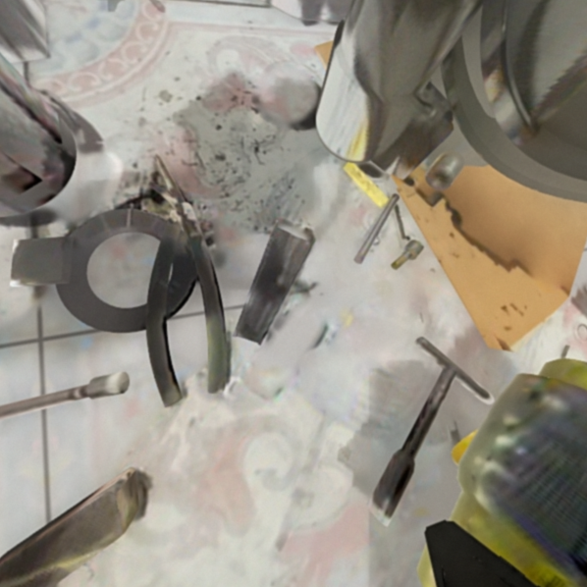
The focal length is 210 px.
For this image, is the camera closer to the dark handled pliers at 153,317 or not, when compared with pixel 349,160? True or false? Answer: true
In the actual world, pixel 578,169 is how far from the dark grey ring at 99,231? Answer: about 0.310 meters
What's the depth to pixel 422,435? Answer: about 0.161 meters
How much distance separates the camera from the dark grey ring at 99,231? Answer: about 0.151 meters
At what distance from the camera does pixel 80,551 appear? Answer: about 0.114 meters
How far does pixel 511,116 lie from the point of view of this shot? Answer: about 0.122 meters
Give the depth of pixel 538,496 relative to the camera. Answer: about 0.067 meters
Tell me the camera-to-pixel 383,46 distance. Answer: about 0.115 meters
